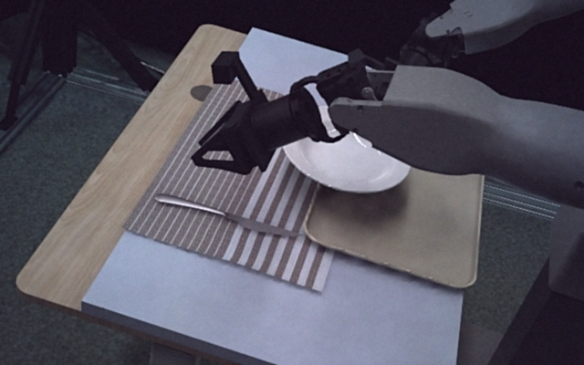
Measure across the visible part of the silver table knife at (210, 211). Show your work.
Real span ≈ 21.5 cm
Endpoints: (156, 195), (293, 237)
Apparent span = √((293 - 156)² + (237 - 195)²) = 143 px
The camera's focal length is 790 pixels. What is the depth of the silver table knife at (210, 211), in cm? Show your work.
Depth = focal length · real span / apparent span = 790 · 21.5 / 143 = 118.8 cm
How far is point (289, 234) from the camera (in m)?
1.17
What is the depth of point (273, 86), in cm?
148.1
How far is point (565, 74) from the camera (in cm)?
254.4
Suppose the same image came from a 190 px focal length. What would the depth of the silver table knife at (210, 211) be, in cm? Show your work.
Depth = focal length · real span / apparent span = 190 · 21.5 / 143 = 28.6 cm
